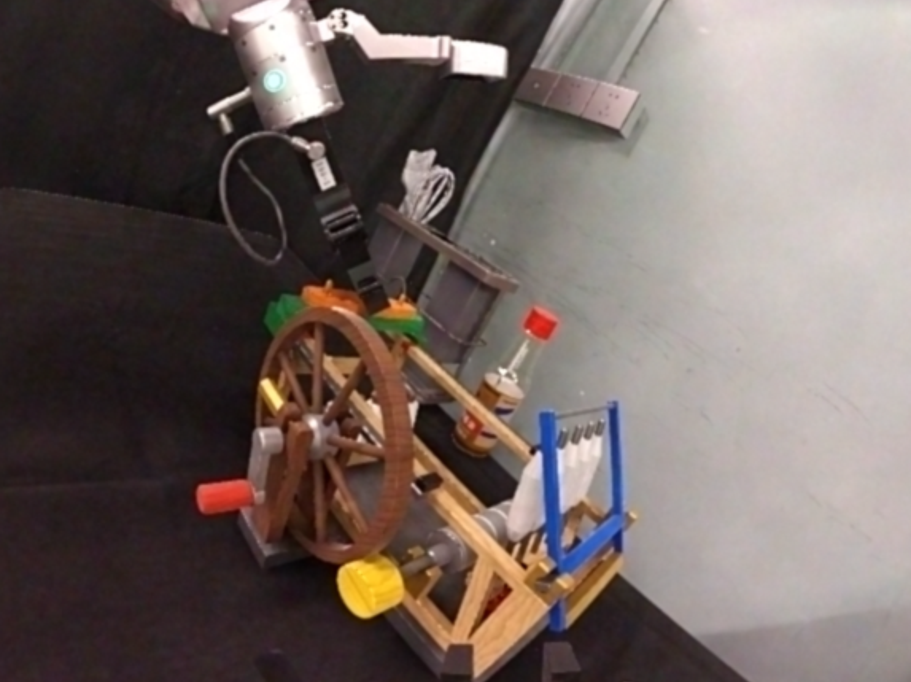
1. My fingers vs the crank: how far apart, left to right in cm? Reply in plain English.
12.5 cm left, more or less.
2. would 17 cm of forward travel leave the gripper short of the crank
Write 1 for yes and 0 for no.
0
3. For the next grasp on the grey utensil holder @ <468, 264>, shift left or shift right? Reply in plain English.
Pretty sure it's left.
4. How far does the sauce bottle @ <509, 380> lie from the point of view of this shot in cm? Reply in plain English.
42.7 cm.
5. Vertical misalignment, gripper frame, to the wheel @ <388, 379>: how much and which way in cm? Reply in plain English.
Estimate: 9.2 cm up.
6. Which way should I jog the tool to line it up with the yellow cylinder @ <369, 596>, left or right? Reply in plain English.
That's left.
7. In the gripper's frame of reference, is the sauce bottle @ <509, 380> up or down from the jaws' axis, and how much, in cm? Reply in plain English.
Move 11.4 cm up.
